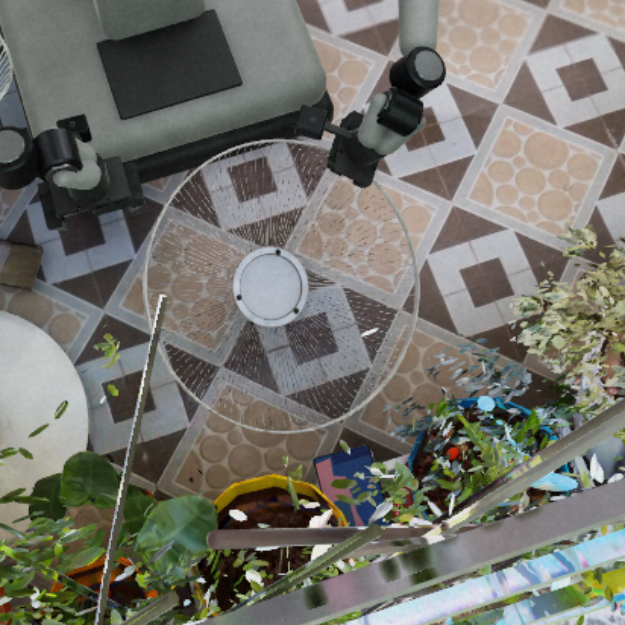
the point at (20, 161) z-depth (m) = 1.62
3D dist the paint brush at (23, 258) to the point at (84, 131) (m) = 0.44
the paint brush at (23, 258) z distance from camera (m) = 2.16
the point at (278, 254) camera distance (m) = 2.06
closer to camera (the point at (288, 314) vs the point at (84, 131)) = point at (84, 131)
